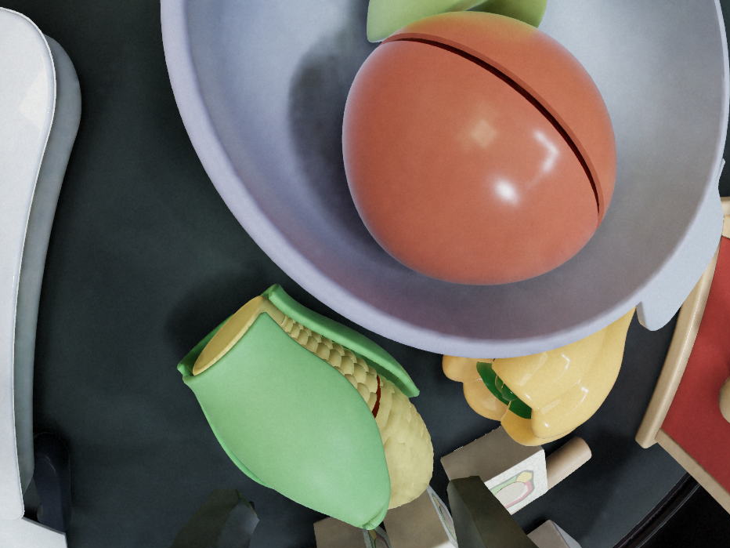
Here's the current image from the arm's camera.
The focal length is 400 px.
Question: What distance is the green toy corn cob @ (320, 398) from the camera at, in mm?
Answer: 80 mm

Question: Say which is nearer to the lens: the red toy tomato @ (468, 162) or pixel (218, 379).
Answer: The red toy tomato @ (468, 162)

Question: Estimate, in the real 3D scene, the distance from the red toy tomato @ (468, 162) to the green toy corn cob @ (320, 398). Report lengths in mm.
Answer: 55 mm

